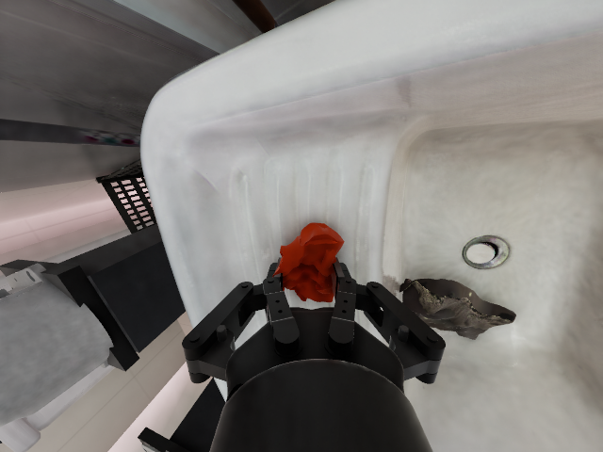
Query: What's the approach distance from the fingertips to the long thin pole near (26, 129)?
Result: 92 mm
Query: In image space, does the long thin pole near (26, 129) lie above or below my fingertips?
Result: above
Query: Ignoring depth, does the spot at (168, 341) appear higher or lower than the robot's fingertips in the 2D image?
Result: lower
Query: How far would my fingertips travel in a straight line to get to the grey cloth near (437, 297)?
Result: 252 mm
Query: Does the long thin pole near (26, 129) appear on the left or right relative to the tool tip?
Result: left
